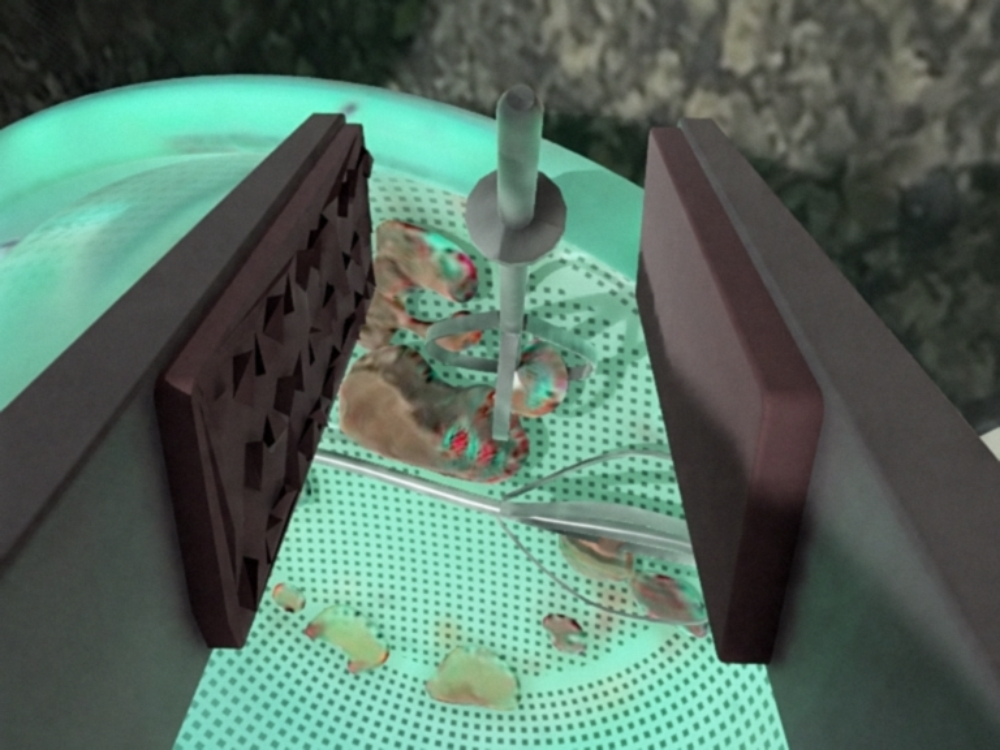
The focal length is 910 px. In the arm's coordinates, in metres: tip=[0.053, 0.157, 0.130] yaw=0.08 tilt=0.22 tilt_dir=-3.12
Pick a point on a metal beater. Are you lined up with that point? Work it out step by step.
Metal beater: at (501, 220)
Spot straight below the gripper: (659, 21)
Offset right in the image ~ -0.008 m
Offset up in the image ~ -0.010 m
Image right, in the arm's axes = (cos(yaw), sin(yaw)) = (cos(0.08), sin(0.08)) = (0.997, 0.080)
Image up, in the arm's axes = (-sin(yaw), cos(yaw)) = (-0.080, 0.997)
Move = offset right * image right + offset up * image up = -0.008 * (0.997, 0.080) + (-0.010) * (-0.080, 0.997) = (-0.007, -0.011) m
Target = tip + move = (0.053, 0.157) + (-0.007, -0.011) = (0.046, 0.146) m
Length of the move = sqrt((-0.007)**2 + (-0.011)**2) = 0.013 m
Lined up (within 0.02 m)? 0.013 < 0.02, so yes
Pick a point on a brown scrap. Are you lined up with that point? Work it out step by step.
Brown scrap: at (380, 384)
Spot straight below the gripper: (659, 21)
Offset right in the image ~ -0.070 m
Offset up in the image ~ -0.103 m
Image right, in the arm's axes = (cos(yaw), sin(yaw)) = (cos(0.08), sin(0.08)) = (0.997, 0.080)
Image up, in the arm's axes = (-sin(yaw), cos(yaw)) = (-0.080, 0.997)
Move = offset right * image right + offset up * image up = -0.070 * (0.997, 0.080) + (-0.103) * (-0.080, 0.997) = (-0.062, -0.108) m
Target = tip + move = (0.053, 0.157) + (-0.062, -0.108) = (-0.009, 0.049) m
Length of the move = sqrt((-0.062)**2 + (-0.108)**2) = 0.125 m
Lined up (within 0.02 m)? 0.125 >= 0.02, so no
